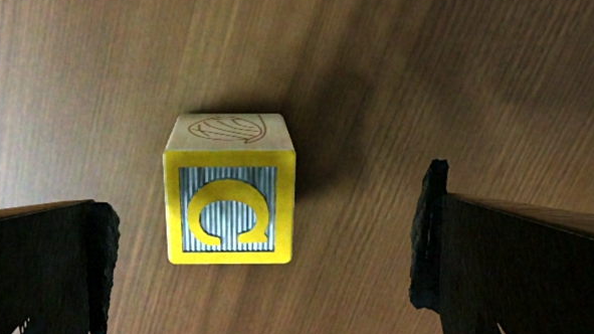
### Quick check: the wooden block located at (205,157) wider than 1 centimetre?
Yes.

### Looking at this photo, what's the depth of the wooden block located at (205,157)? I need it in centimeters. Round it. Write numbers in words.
Ten centimetres.

